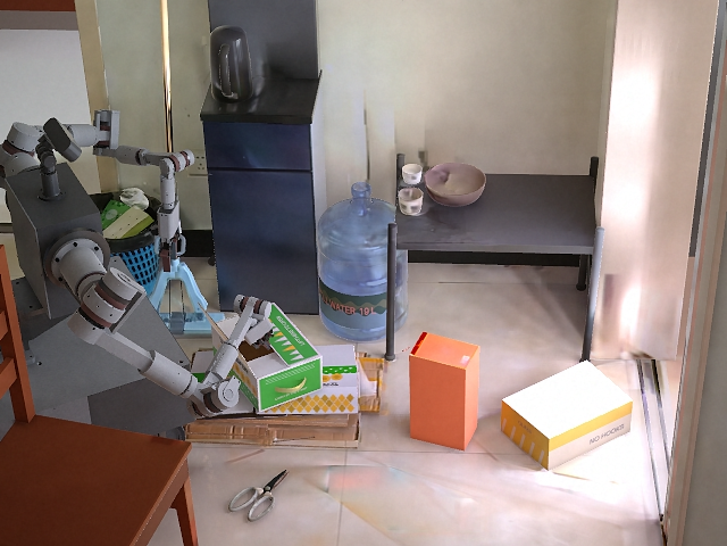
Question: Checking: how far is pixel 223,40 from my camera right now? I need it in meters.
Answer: 4.44 m

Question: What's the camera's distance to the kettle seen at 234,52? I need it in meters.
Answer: 4.46 m

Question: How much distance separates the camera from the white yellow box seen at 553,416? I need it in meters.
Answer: 4.30 m

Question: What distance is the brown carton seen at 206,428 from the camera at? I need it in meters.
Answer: 4.44 m

